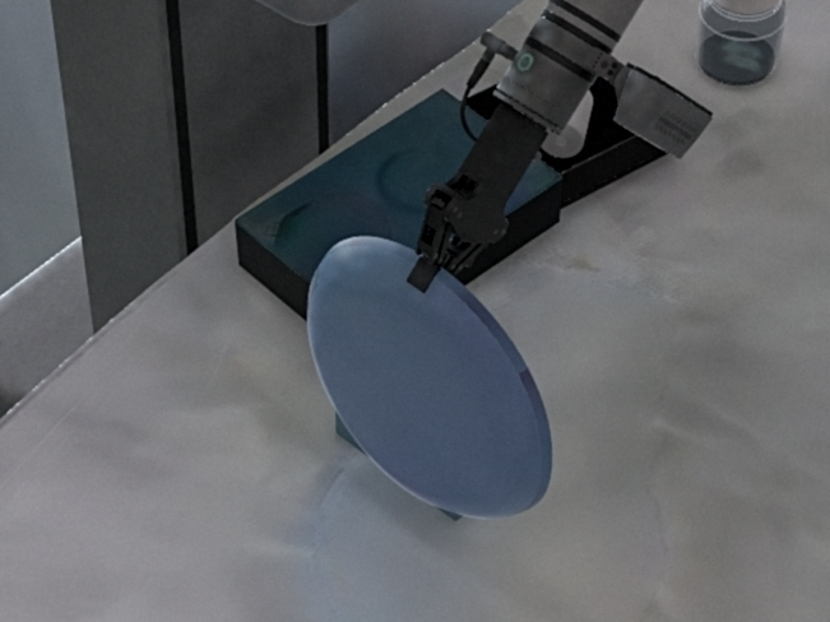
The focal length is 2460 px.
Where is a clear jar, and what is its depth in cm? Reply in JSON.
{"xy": [742, 59], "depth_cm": 226.4}
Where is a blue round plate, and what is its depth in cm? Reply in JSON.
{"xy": [417, 418], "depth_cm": 184.4}
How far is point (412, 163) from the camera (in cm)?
214.1
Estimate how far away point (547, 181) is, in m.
2.121
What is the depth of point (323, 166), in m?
2.142
